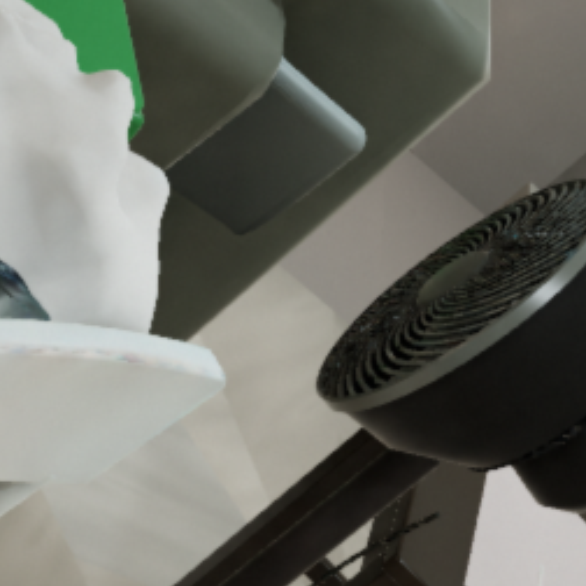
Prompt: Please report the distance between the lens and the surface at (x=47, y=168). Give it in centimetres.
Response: 247 cm

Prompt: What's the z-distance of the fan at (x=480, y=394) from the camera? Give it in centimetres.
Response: 270 cm

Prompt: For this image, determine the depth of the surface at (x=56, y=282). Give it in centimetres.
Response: 250 cm

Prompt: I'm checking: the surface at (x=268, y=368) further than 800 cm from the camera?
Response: No

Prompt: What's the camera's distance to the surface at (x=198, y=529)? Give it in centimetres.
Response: 378 cm

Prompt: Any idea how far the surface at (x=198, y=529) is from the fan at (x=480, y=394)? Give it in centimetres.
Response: 112 cm

